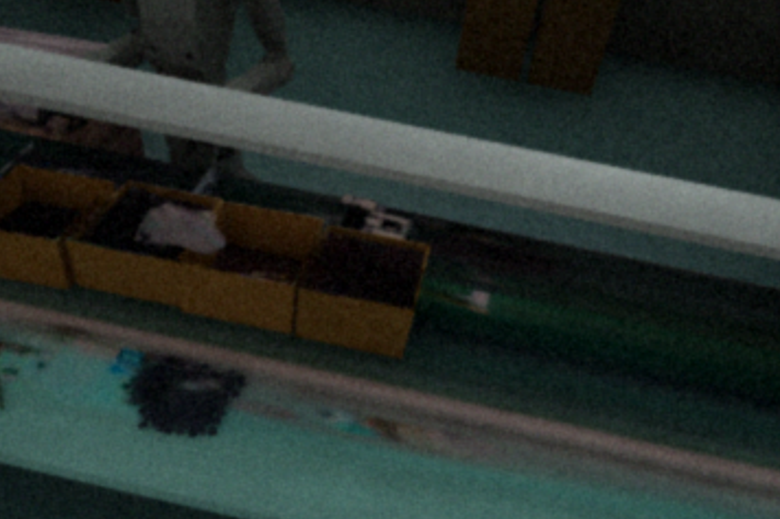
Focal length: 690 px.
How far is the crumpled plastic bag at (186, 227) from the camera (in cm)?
173.7
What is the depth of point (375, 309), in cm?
179.2
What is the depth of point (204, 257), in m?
1.980
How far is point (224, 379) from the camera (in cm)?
173.0
